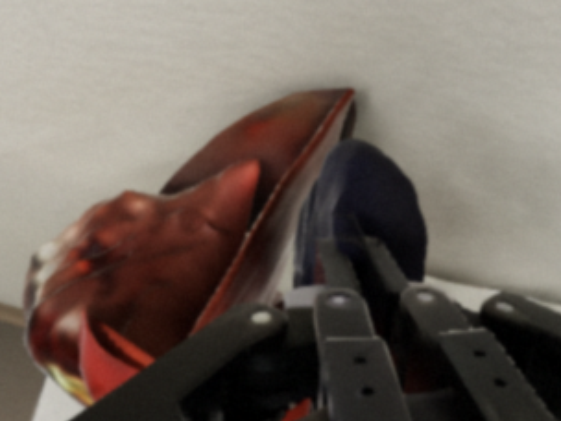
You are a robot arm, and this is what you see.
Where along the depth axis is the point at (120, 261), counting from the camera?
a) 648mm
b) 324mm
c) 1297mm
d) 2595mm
b
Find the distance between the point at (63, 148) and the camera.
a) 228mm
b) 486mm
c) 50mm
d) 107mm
b
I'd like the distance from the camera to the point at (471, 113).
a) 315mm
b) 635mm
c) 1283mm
a
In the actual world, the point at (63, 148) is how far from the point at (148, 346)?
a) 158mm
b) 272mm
b
